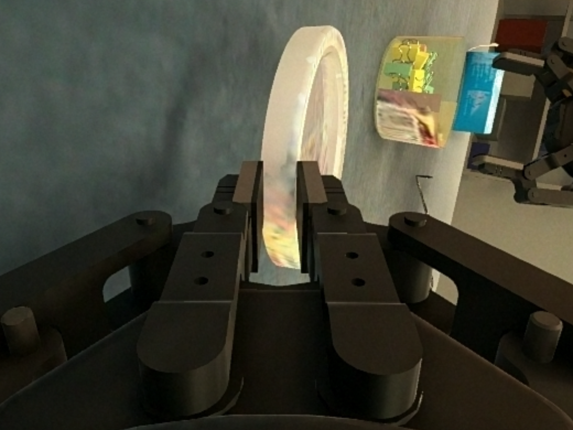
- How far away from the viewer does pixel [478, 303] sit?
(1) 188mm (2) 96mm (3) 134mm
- 2
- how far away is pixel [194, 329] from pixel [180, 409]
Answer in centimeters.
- 1.1cm.
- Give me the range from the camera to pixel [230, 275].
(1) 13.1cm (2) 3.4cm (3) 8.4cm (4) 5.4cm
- 3
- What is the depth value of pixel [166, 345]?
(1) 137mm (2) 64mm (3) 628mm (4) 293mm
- 2
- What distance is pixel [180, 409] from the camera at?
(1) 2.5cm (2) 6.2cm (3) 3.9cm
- 2
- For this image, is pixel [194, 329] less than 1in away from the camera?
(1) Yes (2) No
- 2
